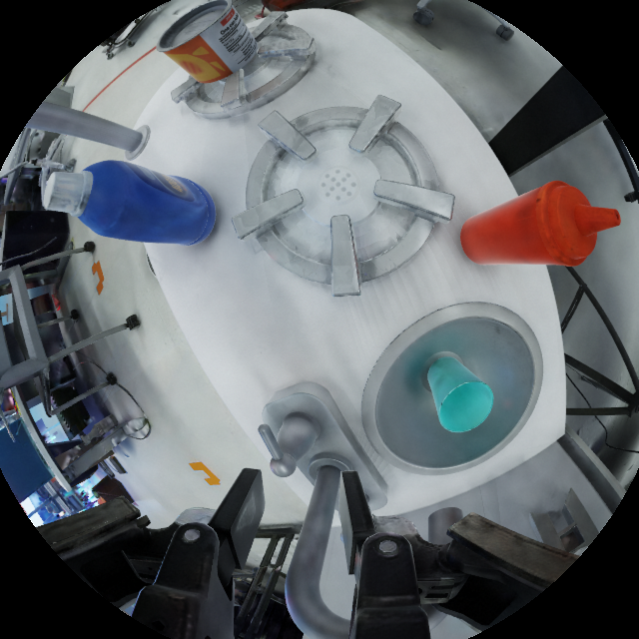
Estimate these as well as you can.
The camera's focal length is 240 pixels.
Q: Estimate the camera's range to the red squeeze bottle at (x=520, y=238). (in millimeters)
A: I'd say 74 mm.
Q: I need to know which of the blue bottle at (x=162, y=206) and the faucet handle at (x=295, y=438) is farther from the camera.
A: The faucet handle sits farther back.
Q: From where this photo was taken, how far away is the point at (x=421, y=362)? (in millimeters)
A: 223 mm from the camera.
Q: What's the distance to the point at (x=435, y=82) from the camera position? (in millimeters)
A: 111 mm or so.
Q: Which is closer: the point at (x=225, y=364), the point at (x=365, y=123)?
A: The closer one is the point at (x=365, y=123).
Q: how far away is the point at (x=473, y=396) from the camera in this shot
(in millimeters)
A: Estimated at 182 mm.
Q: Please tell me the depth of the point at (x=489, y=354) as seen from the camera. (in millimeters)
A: That's 193 mm.
